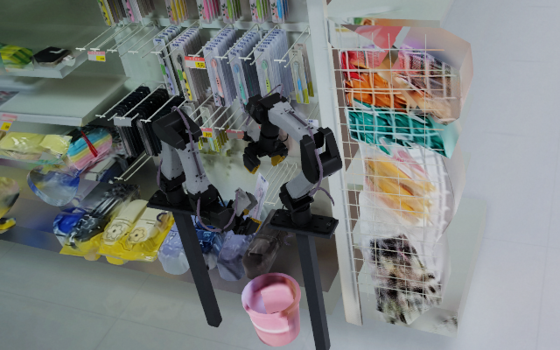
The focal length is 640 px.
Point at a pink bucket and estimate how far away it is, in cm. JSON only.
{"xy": [263, 294], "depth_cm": 248.3}
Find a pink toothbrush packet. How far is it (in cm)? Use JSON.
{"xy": [127, 3], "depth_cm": 214.5}
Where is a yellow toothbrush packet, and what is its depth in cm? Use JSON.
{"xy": [173, 17], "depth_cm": 215.3}
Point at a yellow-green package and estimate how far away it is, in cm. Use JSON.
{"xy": [20, 58], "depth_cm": 229.1}
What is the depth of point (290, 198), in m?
1.918
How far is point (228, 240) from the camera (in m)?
2.572
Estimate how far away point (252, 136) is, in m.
1.948
